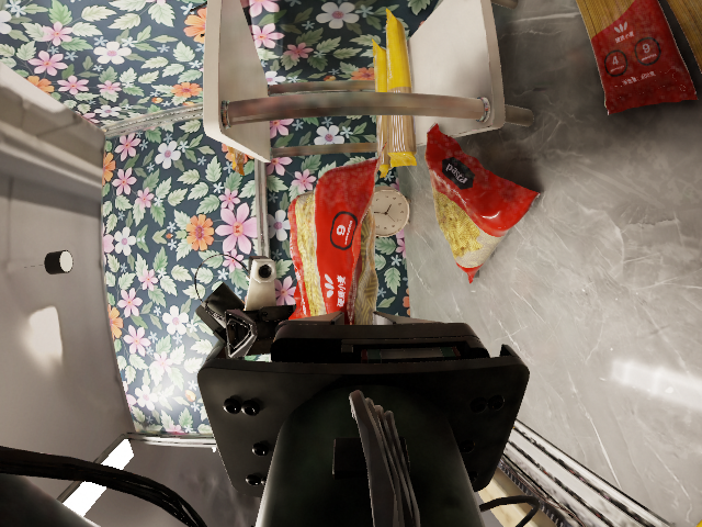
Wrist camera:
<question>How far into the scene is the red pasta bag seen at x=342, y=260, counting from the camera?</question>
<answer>18.4 centimetres.</answer>
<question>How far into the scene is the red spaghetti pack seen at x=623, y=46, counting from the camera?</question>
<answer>14.0 centimetres.</answer>
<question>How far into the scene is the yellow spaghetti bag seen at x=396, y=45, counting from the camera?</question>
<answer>45.0 centimetres.</answer>
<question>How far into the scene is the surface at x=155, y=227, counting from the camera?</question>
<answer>83.6 centimetres.</answer>
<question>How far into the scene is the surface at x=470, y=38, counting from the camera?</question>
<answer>28.8 centimetres.</answer>
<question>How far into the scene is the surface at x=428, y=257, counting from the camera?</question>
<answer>69.3 centimetres.</answer>
